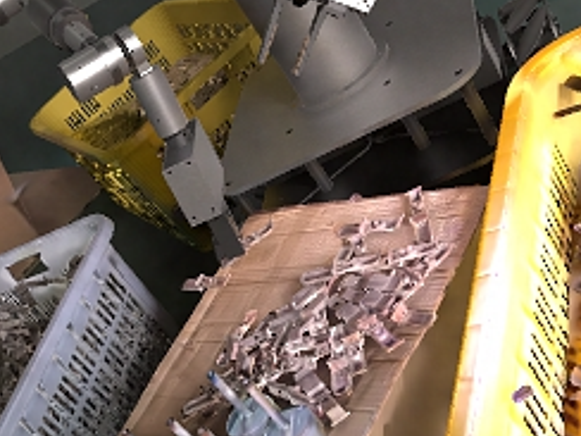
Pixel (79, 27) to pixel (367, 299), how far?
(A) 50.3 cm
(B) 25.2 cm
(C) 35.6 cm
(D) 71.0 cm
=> A
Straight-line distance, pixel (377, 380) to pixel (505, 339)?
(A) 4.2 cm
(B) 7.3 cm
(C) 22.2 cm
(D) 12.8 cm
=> D
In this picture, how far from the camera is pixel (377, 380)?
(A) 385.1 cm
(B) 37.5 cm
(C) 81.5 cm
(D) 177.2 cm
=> C
